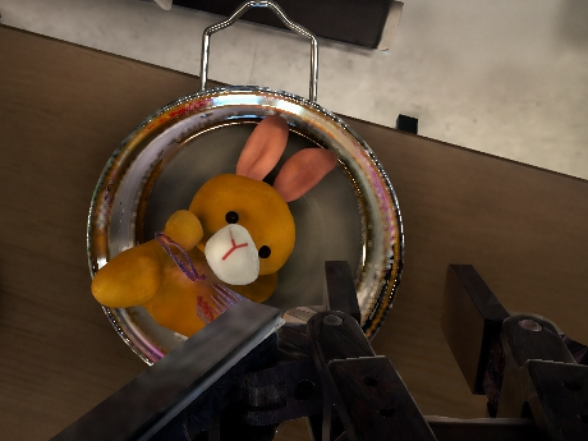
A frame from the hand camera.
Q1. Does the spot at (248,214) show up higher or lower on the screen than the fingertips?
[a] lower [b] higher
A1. [b]

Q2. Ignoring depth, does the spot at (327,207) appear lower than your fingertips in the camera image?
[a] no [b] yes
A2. [a]

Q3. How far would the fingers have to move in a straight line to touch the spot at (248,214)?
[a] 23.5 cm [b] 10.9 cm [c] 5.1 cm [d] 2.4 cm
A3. [c]

